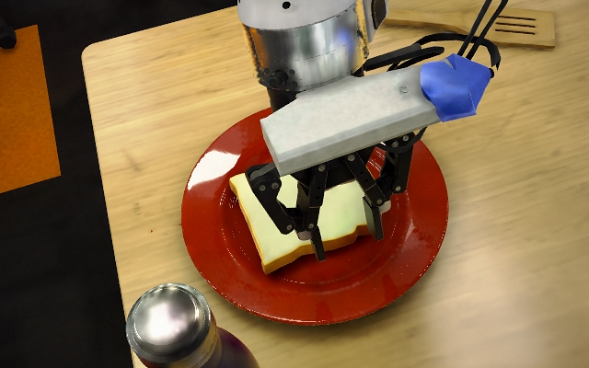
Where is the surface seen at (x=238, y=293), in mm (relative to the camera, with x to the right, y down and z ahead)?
(-50, 98, 608)

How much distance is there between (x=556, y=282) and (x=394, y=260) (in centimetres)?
14.6

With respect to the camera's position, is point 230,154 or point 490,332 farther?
point 230,154

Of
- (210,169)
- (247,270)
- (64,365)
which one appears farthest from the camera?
(64,365)

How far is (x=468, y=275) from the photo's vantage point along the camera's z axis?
62.4cm

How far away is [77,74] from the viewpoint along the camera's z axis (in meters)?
1.975

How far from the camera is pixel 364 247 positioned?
0.645 m

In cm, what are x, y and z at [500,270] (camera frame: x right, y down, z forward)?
(18.9, 7.9, 62.4)

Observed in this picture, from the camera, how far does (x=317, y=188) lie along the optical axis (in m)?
0.539

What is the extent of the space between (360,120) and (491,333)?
0.885 feet

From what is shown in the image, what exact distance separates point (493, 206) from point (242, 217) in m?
0.247

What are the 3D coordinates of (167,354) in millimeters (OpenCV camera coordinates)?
(-62, 84, 334)

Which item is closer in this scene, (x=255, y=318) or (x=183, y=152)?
(x=255, y=318)

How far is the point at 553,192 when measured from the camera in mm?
667

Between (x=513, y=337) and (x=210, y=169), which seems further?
(x=210, y=169)

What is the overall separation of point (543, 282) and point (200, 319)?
38.6 cm

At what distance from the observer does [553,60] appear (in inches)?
30.16

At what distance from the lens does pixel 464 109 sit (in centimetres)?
43.2

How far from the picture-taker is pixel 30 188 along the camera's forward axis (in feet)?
5.760

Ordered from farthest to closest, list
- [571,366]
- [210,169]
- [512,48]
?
[512,48], [210,169], [571,366]

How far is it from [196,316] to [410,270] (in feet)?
1.012

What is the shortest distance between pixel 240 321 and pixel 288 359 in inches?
2.24

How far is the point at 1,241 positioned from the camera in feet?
5.482
